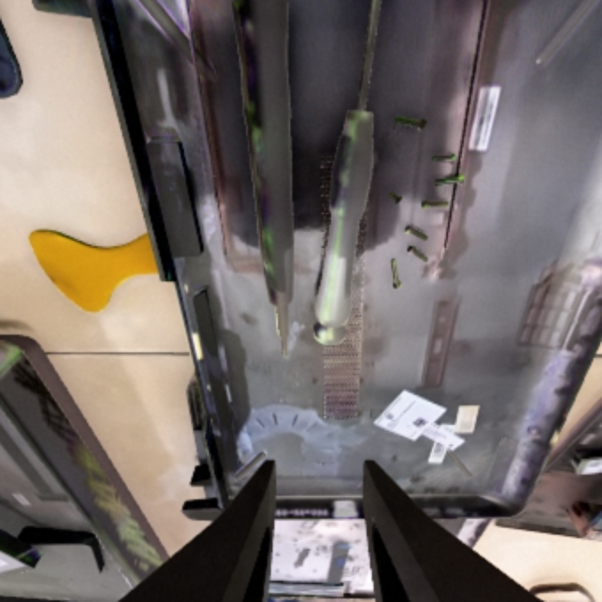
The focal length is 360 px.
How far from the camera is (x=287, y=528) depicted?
1.100 feet

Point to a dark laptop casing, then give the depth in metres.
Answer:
(57, 390), 0.243 metres

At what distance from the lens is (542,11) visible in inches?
4.43

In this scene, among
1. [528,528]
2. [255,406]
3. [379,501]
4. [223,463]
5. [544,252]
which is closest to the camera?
[379,501]

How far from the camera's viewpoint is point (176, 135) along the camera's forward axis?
140mm

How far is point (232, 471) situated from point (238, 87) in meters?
0.24

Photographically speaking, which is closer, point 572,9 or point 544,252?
point 572,9

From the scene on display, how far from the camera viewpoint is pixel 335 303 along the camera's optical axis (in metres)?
0.16

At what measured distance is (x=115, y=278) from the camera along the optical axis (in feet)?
0.63

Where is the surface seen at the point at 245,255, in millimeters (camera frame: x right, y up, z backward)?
(-26, 23, -170)

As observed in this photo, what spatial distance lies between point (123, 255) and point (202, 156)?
7.2 centimetres

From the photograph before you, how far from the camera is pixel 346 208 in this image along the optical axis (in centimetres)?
13.7

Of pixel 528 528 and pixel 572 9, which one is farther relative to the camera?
pixel 528 528

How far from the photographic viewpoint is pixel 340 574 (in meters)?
0.39

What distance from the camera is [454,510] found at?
0.893 feet

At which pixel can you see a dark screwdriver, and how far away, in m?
[264,77], 0.112 m

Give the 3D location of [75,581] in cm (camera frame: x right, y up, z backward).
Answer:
(-21.3, -26.0, -37.4)

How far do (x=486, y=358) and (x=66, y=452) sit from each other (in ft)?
0.88

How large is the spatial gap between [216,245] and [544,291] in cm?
16.3
